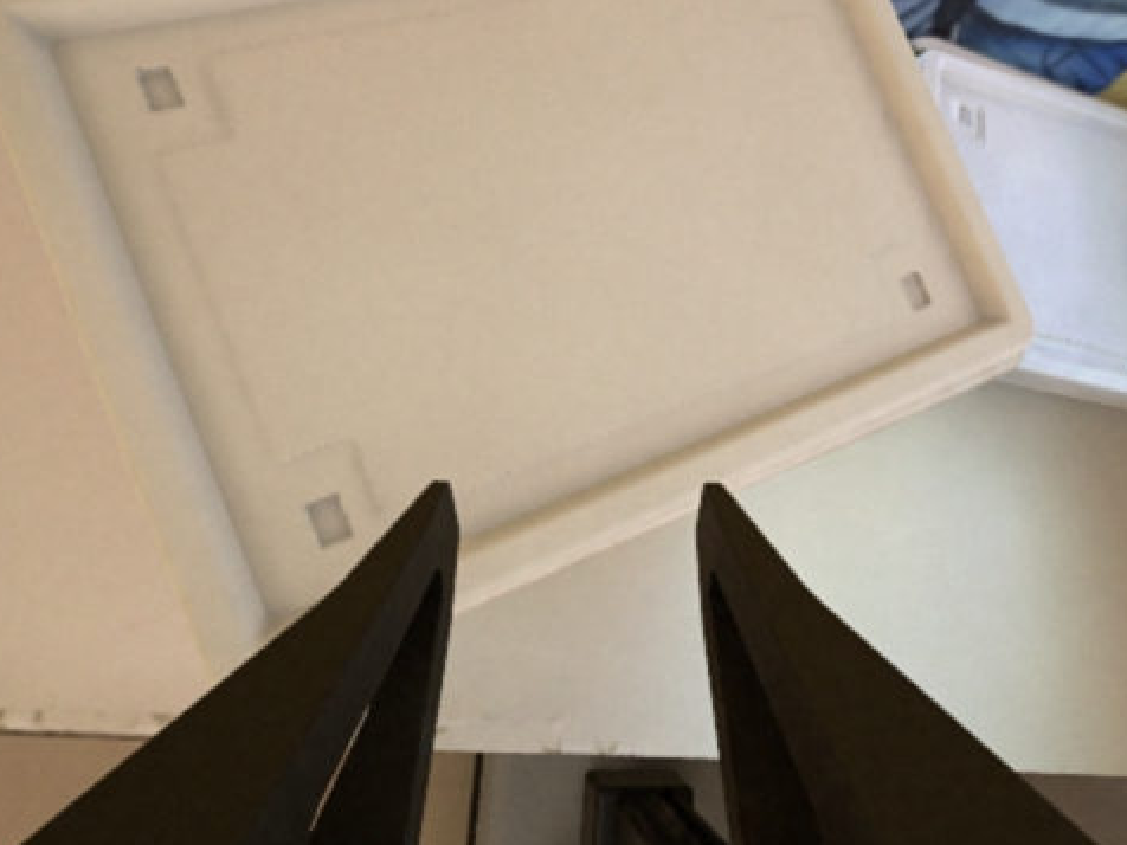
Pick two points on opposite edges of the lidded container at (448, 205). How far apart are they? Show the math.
Real span ≈ 45.1 cm
Edge pixels: (80, 344), (904, 34)
Apparent span = sqrt((904 - 80)^2 + (344 - 34)^2) = 880 px
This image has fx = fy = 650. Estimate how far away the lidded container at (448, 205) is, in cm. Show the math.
Distance from the camera = focal length * real span / apparent span = 650 * 45.1 / 880 = 33.3 cm
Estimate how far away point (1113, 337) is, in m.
0.66
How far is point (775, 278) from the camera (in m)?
0.35
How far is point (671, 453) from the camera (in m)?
0.32
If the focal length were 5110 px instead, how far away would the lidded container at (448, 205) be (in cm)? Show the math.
Distance from the camera = focal length * real span / apparent span = 5110 * 45.1 / 880 = 261.9 cm
